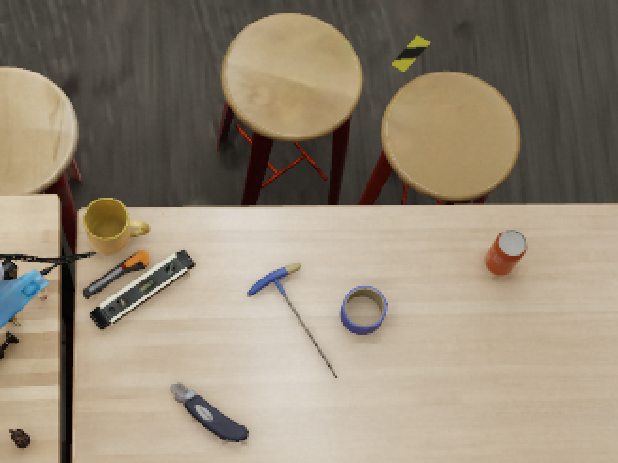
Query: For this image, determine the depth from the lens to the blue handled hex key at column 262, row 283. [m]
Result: 2.71
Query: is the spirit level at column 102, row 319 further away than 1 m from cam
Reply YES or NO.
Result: YES
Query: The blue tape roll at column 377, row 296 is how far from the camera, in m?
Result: 2.69
